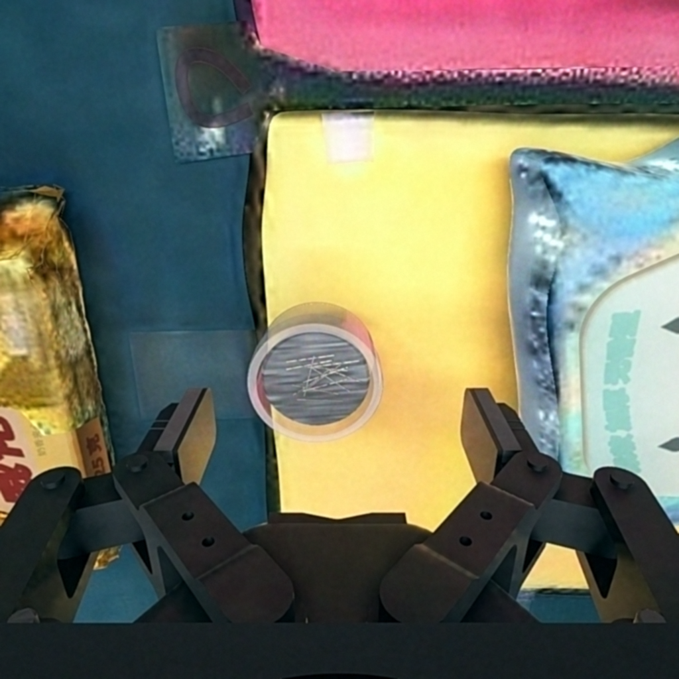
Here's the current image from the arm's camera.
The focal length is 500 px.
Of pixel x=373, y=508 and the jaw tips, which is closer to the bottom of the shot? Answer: Pixel x=373, y=508.
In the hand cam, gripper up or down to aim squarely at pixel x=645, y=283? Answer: Up.
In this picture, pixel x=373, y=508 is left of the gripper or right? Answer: Right.
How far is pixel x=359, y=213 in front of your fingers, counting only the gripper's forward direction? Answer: 8.9 centimeters.
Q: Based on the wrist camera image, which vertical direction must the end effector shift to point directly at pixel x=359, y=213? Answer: Up.
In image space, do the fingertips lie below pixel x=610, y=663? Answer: No.
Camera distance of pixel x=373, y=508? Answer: 30.7 centimeters.
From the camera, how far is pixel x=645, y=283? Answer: 19.3 centimeters.
